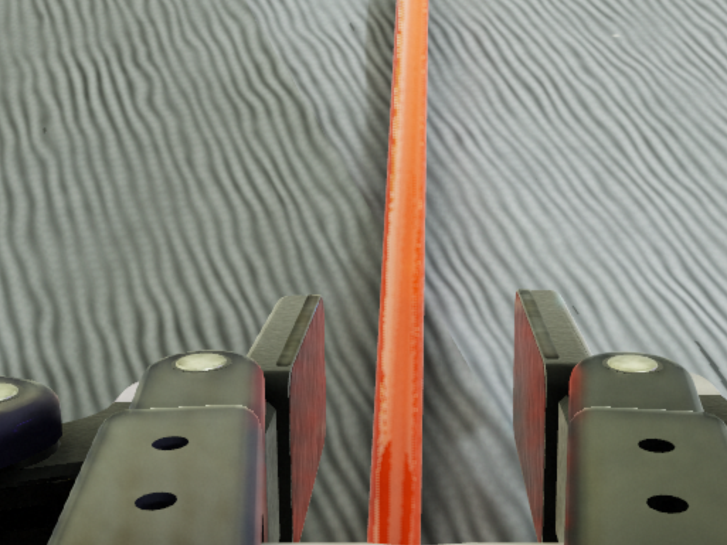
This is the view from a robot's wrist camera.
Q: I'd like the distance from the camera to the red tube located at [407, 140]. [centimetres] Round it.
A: 19 centimetres
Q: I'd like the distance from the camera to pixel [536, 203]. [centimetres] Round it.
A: 19 centimetres
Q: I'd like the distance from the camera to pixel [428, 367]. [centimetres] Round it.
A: 17 centimetres
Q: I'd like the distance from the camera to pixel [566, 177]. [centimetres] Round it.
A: 20 centimetres
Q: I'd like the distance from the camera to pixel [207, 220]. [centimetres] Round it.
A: 19 centimetres
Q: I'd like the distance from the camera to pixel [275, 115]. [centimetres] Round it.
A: 21 centimetres
